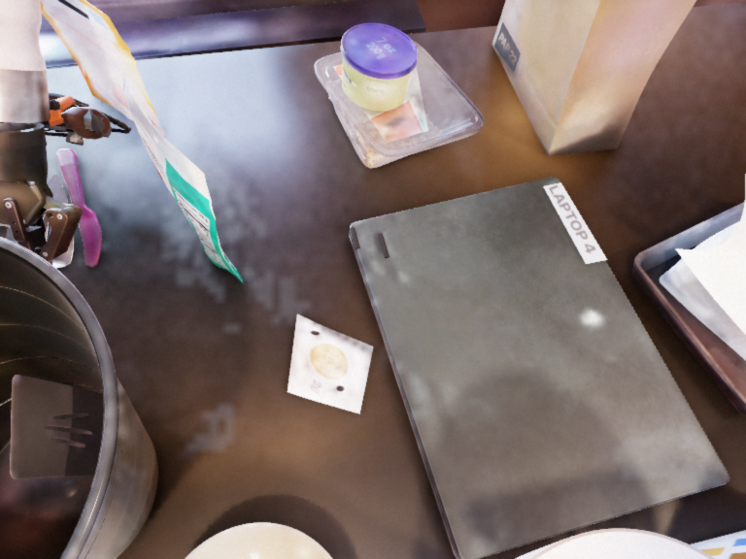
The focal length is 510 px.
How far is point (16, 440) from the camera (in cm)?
26.5
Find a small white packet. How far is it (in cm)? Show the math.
Position in the image: (344, 363)
Endpoints: (292, 353), (368, 375)
Apparent size = √((368 − 292)² + (375 − 353)²) = 79 px
Physical size ≈ 8.7 cm
Depth = focal length × physical size ÷ apparent size = 510 × 8.7 ÷ 79 = 56.2 cm
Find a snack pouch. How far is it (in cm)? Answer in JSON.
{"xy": [197, 198], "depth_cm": 45.8}
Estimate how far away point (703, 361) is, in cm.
59.2
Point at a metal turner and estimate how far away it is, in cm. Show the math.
Position in the image: (25, 431)
Endpoints: (55, 477), (58, 383)
Apparent size = √((58 − 55)² + (477 − 383)²) = 94 px
Physical size ≈ 5.4 cm
Depth = focal length × physical size ÷ apparent size = 510 × 5.4 ÷ 94 = 29.3 cm
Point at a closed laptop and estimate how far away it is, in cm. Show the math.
Position in the image: (522, 390)
Endpoints: (485, 192), (594, 523)
Apparent size = √((594 − 485)² + (523 − 192)²) = 348 px
Physical size ≈ 38.8 cm
Depth = focal length × physical size ÷ apparent size = 510 × 38.8 ÷ 348 = 56.9 cm
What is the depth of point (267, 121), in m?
0.709
